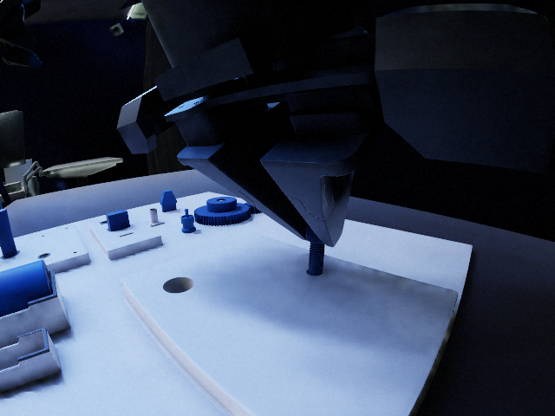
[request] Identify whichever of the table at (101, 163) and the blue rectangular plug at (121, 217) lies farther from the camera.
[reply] table
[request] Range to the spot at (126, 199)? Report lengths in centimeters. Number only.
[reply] 43.9
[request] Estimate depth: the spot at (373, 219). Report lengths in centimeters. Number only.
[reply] 29.5
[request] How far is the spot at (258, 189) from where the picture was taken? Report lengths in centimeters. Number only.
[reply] 11.6
